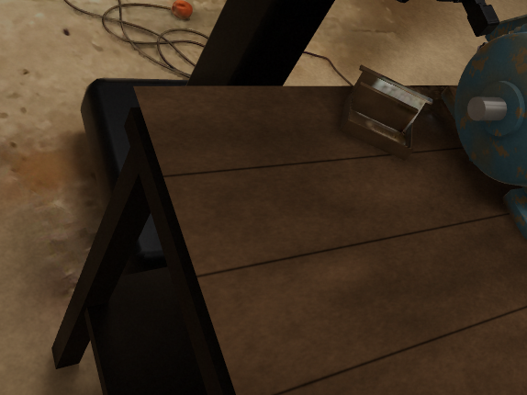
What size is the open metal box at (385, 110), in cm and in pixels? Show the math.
Physical span ≈ 12.4 cm
Endpoints: (370, 145), (398, 82)
Span in pixels = sqrt((398 - 370)^2 + (145 - 82)^2) = 69 px
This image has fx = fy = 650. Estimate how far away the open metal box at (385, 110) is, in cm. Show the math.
Depth = focal length * physical span / span in pixels = 650 * 12.4 / 69 = 116.8 cm
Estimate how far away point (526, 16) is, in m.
1.222
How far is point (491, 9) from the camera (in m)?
1.188
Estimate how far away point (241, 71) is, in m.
1.510
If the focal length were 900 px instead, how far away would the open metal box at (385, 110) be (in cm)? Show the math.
Depth = focal length * physical span / span in pixels = 900 * 12.4 / 69 = 161.7 cm
